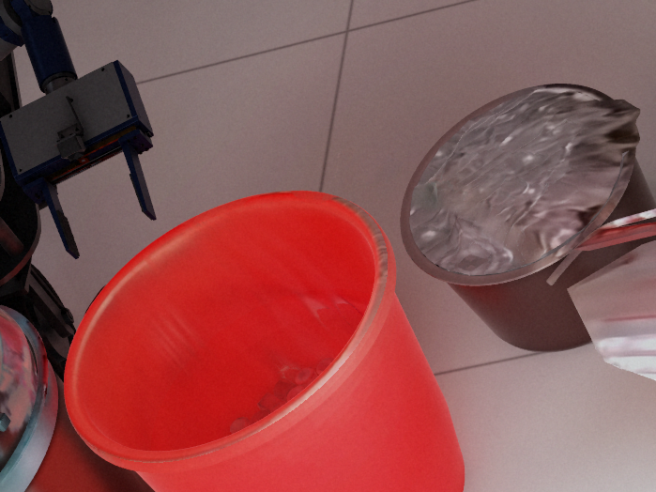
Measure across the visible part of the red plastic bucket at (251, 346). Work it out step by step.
Physical size ≈ 39.6 cm
Edges: (65, 365), (429, 365)
Size in pixels = 429 − 65 = 364 px
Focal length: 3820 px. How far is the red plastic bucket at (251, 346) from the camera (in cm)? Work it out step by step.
Depth = focal length × physical size ÷ size in pixels = 3820 × 39.6 ÷ 364 = 415.6 cm
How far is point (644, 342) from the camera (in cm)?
404.4
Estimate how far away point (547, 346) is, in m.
4.31
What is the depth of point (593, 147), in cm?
423.1
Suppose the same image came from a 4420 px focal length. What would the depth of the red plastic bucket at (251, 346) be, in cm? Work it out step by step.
Depth = focal length × physical size ÷ size in pixels = 4420 × 39.6 ÷ 364 = 480.9 cm
